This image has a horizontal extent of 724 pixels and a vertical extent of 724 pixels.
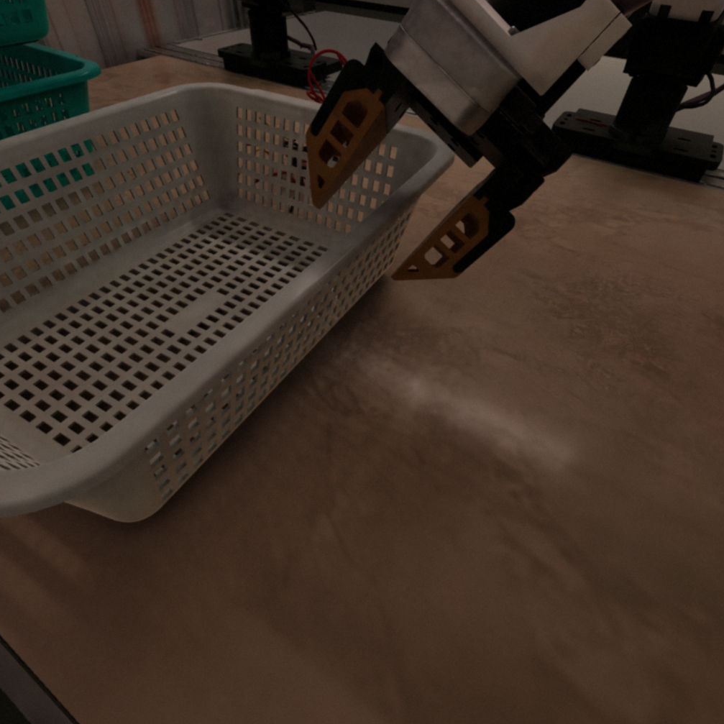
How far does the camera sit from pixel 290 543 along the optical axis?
22.8 cm

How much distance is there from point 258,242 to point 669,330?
35.2 cm

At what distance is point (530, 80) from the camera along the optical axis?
0.148 meters

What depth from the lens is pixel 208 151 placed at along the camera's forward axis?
1.375ft

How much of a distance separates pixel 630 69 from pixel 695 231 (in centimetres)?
22.3

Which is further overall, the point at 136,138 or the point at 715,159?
the point at 715,159

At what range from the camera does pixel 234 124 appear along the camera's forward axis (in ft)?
1.329

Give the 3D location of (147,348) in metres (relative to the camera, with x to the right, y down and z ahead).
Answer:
(-0.154, -0.010, 0.319)

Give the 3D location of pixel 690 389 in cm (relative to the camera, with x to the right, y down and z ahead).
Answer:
(22.9, 1.9, 30.9)

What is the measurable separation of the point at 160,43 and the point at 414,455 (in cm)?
107.5

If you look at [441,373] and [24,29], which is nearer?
[441,373]

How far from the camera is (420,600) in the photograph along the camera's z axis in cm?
21.1

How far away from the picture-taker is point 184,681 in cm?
18.7

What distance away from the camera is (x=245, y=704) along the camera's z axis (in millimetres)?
182

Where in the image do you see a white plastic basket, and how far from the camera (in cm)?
(46, 469), 13.5 cm

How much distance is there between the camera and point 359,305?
360 mm

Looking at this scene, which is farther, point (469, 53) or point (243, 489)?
point (243, 489)

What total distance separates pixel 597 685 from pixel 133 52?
3.839 ft
